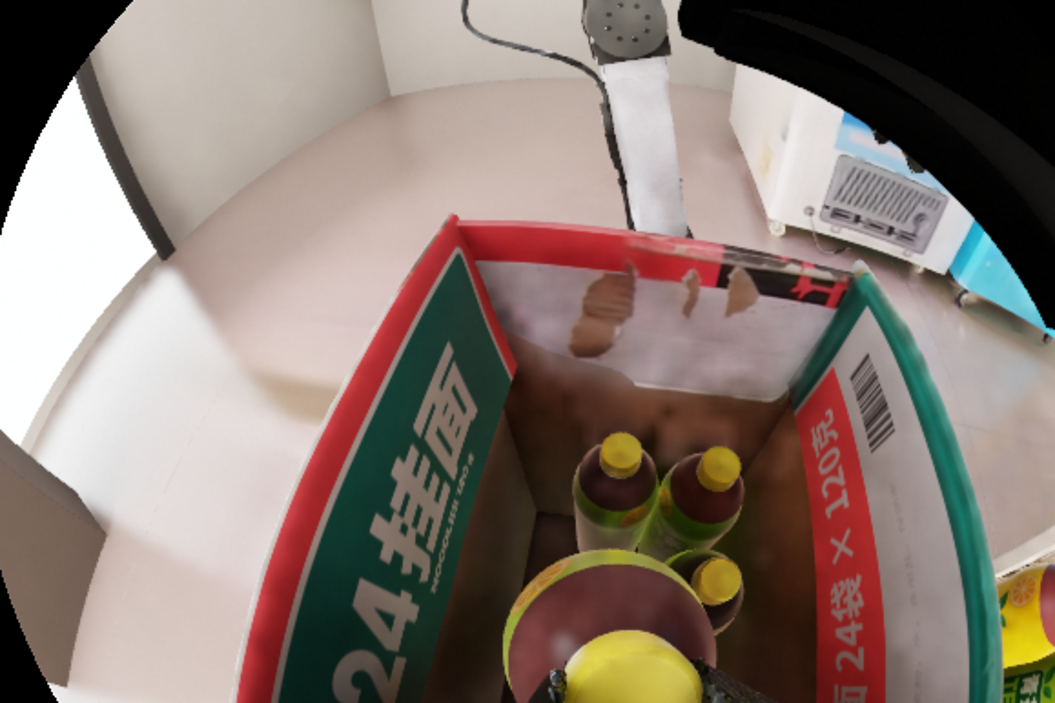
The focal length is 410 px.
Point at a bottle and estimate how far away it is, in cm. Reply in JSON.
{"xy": [620, 514], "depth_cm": 31.2}
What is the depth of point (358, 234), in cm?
101.6
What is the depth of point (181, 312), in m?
0.909
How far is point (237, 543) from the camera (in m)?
0.490
